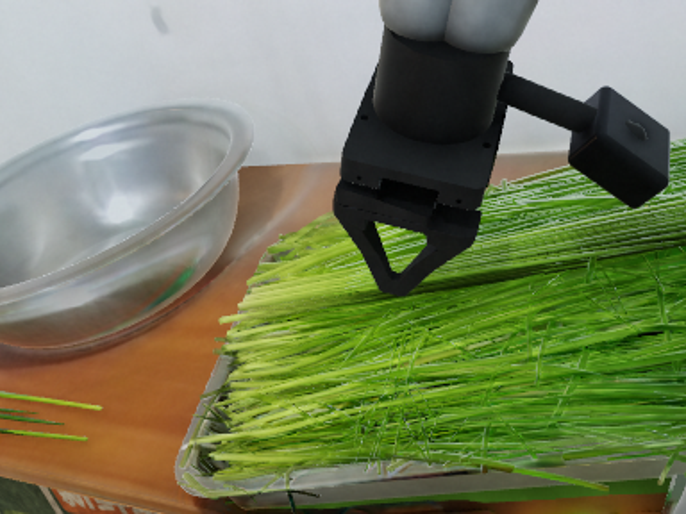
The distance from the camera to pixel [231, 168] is 29.7 inches.
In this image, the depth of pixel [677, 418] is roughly 17.8 inches.
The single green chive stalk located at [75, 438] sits 26.5 inches from the camera.
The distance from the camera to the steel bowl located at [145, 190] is 38.2 inches.
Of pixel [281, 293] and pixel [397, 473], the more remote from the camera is pixel [281, 293].
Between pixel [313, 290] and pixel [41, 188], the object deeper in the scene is pixel [41, 188].
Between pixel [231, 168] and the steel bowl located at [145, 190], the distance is 9.7 inches.
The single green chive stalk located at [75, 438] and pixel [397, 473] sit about 11.3 inches from each other.
